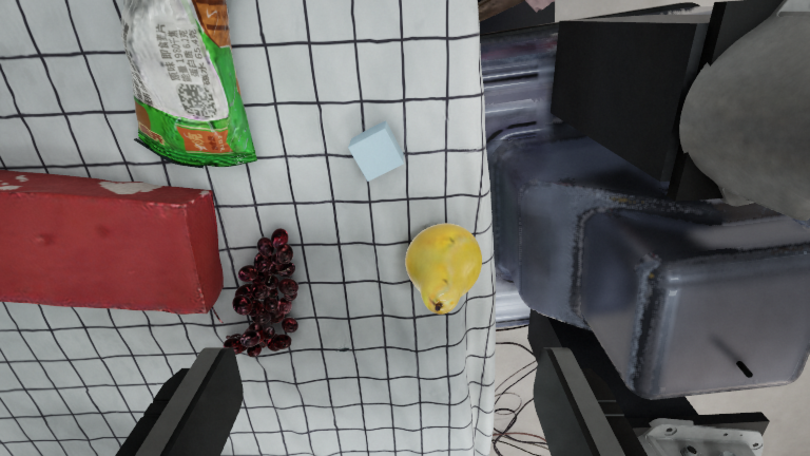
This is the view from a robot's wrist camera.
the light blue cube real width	40 millimeters
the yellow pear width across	73 millimeters
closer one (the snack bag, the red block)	The snack bag
